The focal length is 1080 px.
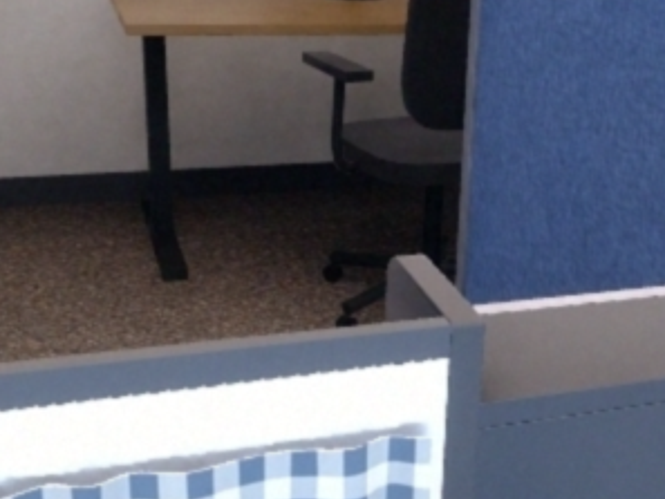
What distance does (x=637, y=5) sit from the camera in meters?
1.021

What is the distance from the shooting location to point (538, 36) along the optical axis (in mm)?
1246

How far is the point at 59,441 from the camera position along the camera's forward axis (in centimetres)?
32.4

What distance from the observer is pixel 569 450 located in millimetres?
377

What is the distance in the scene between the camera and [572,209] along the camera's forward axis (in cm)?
119.3

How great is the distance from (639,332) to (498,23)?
3.295 ft

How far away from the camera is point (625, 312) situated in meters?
0.432

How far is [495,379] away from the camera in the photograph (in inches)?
14.82

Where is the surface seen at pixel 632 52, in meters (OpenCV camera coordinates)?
(0.296, -0.195, 1.036)

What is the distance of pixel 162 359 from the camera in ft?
1.059

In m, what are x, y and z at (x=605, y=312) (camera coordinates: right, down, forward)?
(0.112, 0.026, 0.431)

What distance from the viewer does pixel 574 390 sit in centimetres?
36.9

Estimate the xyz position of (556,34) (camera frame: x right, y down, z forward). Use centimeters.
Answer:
(25.4, -24.4, 119.9)
